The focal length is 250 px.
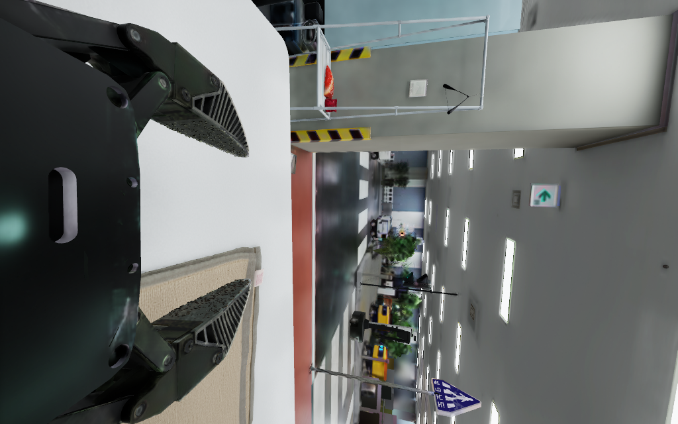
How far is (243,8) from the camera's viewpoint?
38.9cm

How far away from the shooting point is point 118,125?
0.216ft

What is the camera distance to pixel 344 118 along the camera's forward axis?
197.7 cm

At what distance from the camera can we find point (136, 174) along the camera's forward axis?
71mm

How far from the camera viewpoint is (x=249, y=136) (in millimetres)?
418

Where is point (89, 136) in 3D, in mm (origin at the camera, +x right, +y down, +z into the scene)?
(-60, -18, 60)

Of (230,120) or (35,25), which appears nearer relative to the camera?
(35,25)

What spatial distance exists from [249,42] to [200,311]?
440 millimetres

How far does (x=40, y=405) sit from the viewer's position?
0.050 m

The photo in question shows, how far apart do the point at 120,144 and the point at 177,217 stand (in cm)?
25.9

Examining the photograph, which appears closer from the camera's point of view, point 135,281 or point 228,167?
point 135,281

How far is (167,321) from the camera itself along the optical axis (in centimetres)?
12.0

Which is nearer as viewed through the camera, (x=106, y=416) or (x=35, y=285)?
(x=35, y=285)

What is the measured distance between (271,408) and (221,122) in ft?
2.051

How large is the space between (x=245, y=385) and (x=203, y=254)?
26.0cm

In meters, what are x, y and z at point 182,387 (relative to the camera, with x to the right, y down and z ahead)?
(-0.066, 0.074, 0.104)

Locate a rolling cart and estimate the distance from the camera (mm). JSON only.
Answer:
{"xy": [321, 57], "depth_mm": 1769}

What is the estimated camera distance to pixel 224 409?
36.9cm
